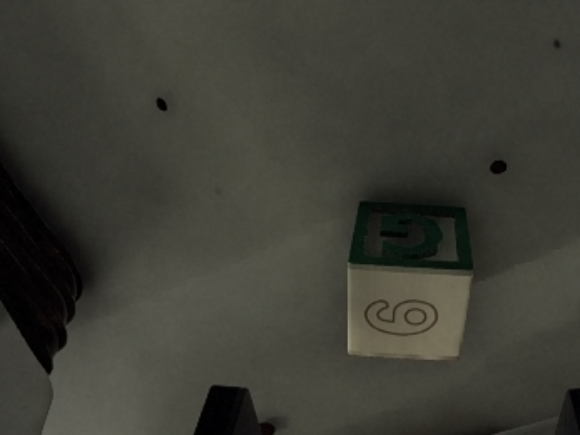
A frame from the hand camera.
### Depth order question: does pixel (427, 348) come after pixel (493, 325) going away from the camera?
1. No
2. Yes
1

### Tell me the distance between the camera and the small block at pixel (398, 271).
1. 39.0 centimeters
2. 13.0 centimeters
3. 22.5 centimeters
2

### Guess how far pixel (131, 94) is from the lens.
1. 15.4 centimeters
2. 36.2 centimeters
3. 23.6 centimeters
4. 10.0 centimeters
1

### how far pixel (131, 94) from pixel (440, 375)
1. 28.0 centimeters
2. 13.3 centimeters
2

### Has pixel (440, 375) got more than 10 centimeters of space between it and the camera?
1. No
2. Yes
2

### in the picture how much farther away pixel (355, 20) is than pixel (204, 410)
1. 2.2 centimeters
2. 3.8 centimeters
2

